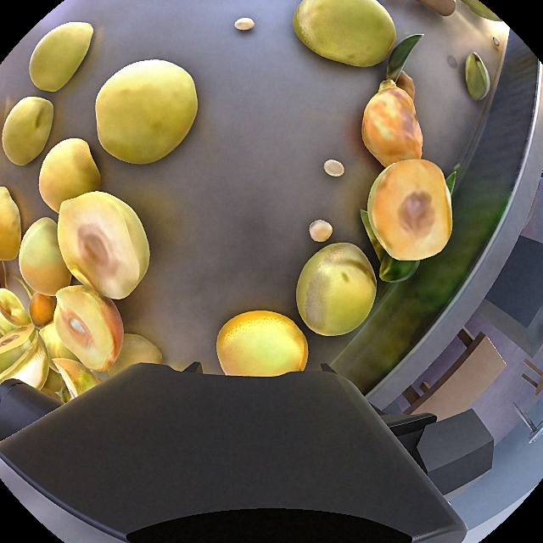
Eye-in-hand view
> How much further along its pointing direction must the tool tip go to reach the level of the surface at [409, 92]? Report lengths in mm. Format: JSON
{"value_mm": 14}
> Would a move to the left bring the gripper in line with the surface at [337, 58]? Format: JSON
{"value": false}
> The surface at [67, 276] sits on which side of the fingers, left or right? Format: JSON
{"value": "left"}
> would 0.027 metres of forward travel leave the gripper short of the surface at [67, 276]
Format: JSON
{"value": false}
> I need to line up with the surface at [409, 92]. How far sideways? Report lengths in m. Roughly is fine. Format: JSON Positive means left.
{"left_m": -0.09}
